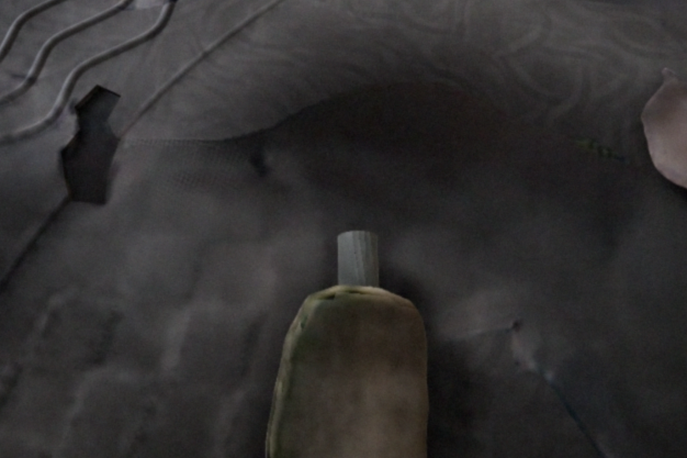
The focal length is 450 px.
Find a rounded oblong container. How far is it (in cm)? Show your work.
Pixel: (348, 365)
Opposite edges: (274, 388), (426, 381)
Apparent span = √((426 − 274)² + (388 − 381)²) = 152 px
True span ≈ 3.6 cm
Distance = focal length × true span ÷ apparent span = 450 × 3.6 ÷ 152 = 10.7 cm
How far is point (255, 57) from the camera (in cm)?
15.4
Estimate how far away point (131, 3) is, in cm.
16.3
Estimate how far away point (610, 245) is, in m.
0.13
